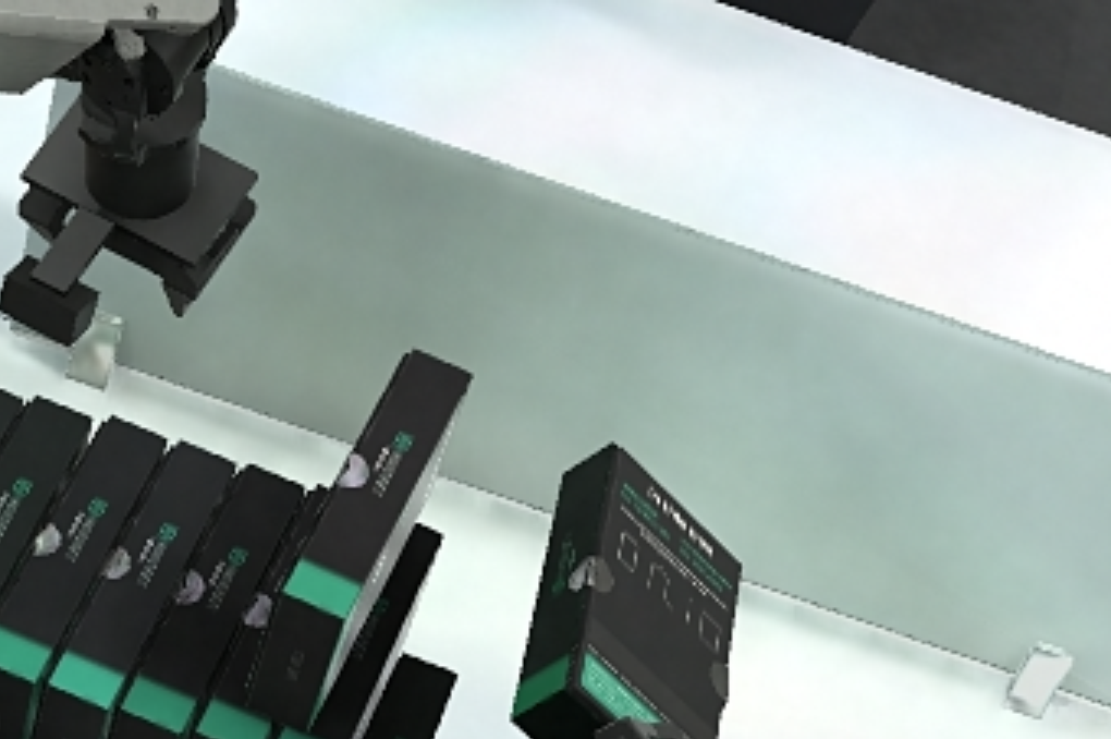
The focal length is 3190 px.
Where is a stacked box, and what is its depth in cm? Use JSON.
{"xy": [413, 429], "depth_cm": 175.6}
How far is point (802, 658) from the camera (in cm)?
228.2
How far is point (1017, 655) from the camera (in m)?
2.269
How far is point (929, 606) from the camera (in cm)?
225.5
